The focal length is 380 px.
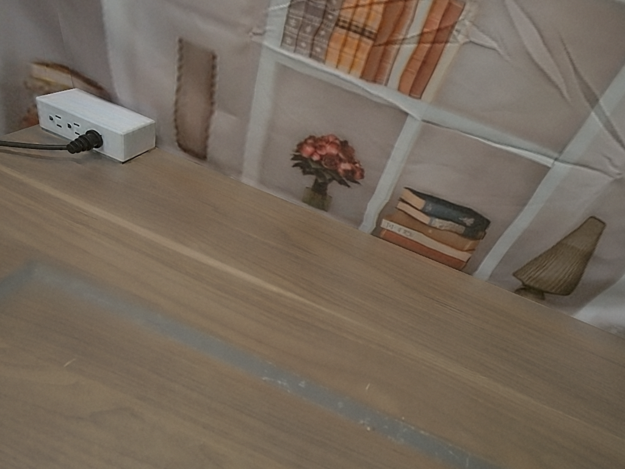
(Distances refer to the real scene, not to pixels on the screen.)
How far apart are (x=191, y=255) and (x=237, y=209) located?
0.362ft

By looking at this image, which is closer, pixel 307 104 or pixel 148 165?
pixel 307 104

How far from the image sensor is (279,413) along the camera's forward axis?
12.53 inches

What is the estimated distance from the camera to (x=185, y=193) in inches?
20.43

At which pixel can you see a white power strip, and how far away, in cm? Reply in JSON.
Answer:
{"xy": [117, 145], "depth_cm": 51.7}

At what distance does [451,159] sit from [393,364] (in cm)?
25.2

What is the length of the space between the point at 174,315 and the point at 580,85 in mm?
467

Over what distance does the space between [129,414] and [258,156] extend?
1.181ft

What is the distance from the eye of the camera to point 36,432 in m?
0.26

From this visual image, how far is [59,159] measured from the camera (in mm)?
507

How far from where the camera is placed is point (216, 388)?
0.32 metres

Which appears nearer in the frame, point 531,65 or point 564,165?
point 531,65

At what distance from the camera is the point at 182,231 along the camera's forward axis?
46.0 centimetres

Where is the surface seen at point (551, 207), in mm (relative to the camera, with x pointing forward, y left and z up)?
(466, -289, 33)

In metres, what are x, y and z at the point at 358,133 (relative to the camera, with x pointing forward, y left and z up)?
(0.482, -0.058, 0.127)

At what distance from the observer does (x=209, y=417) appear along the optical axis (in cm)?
30.1

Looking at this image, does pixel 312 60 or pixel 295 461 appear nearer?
pixel 295 461

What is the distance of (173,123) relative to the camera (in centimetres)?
55.0
